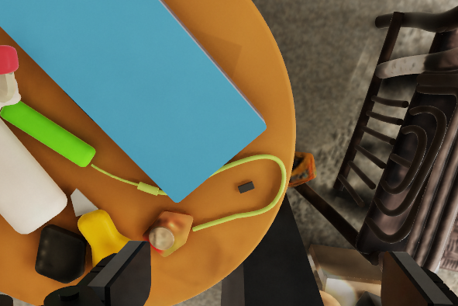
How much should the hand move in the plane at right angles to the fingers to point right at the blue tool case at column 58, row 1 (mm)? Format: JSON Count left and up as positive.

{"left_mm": 123, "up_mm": 118}

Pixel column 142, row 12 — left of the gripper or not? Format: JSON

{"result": true}

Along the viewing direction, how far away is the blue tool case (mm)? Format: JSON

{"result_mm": 225}

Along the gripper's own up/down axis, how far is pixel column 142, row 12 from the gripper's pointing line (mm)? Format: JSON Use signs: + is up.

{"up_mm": 112}

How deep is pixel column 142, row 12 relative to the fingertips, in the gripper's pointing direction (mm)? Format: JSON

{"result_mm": 94}

